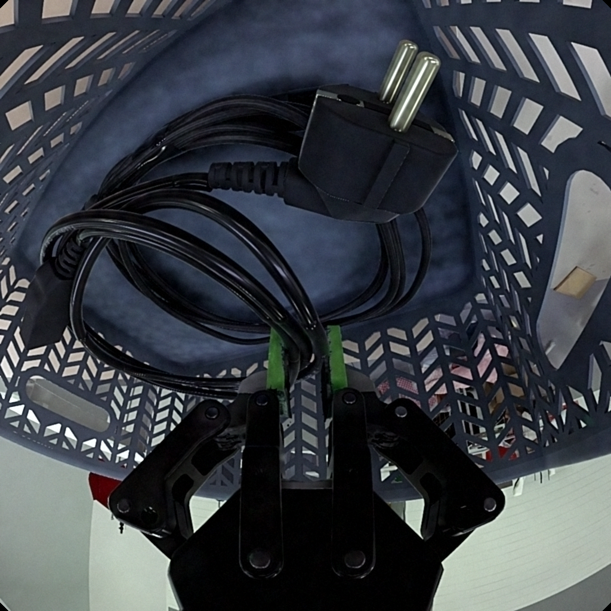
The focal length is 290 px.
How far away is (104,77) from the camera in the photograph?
3.05 inches

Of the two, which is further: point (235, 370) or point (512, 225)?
point (235, 370)

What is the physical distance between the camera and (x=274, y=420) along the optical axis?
0.10m

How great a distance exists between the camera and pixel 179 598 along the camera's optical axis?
0.05 m

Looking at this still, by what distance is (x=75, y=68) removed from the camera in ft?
0.12

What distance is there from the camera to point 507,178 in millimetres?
73

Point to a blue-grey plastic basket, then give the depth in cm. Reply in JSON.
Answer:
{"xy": [194, 44], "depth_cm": 7.3}

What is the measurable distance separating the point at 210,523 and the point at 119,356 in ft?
0.41

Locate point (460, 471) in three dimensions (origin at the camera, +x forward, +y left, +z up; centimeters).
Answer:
(7.7, -5.2, -5.5)

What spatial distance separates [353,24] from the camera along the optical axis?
0.229 ft

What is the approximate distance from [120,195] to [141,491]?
97mm

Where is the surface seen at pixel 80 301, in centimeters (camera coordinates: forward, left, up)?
(10.0, 9.6, 0.2)

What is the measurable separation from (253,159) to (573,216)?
1.79m

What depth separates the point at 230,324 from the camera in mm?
192

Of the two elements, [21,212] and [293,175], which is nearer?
[293,175]

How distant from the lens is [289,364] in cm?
14.4

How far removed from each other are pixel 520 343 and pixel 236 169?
0.464ft

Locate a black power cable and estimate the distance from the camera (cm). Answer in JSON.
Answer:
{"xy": [404, 148], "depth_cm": 5.1}

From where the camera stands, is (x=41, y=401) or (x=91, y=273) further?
(x=41, y=401)
